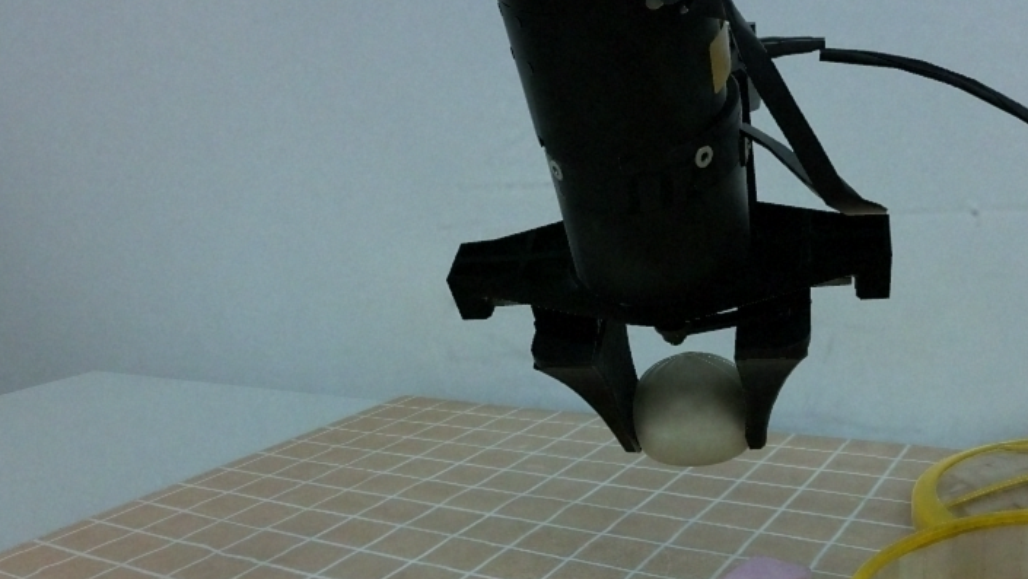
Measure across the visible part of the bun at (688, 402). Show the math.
Real size ≈ 4.5 cm
Edge pixels: (685, 351), (692, 466)
Size in the image = √((692 − 685)² + (466 − 351)²) = 115 px
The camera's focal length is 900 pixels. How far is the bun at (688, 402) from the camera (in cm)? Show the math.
Distance from the camera = focal length × real size ÷ size in the image = 900 × 4.5 ÷ 115 = 35.2 cm
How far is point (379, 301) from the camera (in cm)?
97.4
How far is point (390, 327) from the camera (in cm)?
97.8
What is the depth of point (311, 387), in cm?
107.3
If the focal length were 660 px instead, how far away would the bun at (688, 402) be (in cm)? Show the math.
Distance from the camera = focal length × real size ÷ size in the image = 660 × 4.5 ÷ 115 = 25.8 cm
